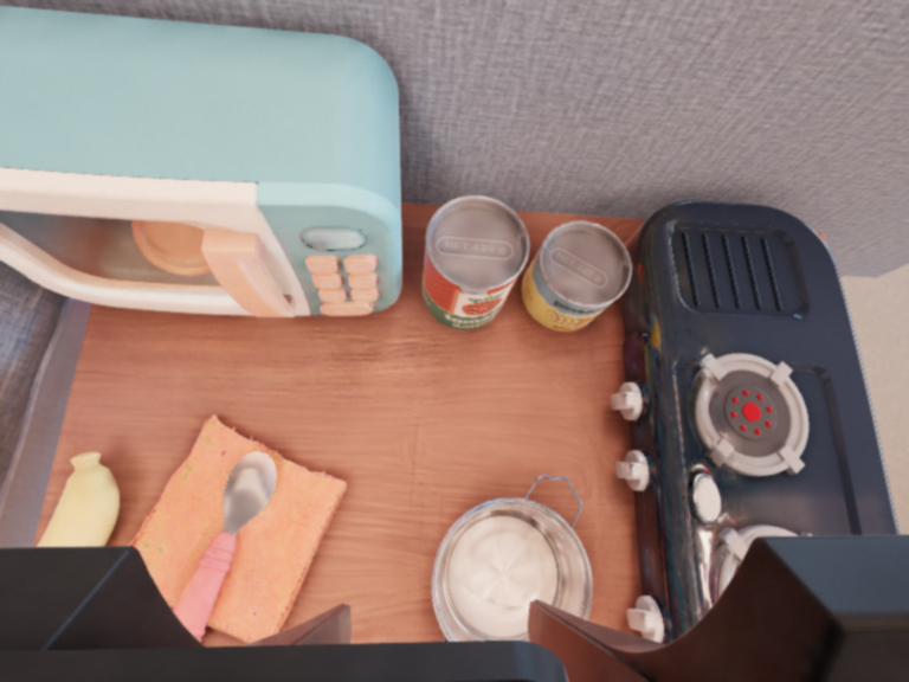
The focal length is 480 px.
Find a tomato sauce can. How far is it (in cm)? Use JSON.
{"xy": [453, 287], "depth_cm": 29.9}
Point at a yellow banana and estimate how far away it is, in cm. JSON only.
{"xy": [96, 489], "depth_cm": 28.9}
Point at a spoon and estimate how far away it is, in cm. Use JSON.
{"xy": [239, 504], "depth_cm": 31.2}
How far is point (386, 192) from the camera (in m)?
0.240
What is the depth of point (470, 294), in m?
0.292
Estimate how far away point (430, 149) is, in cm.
34.8
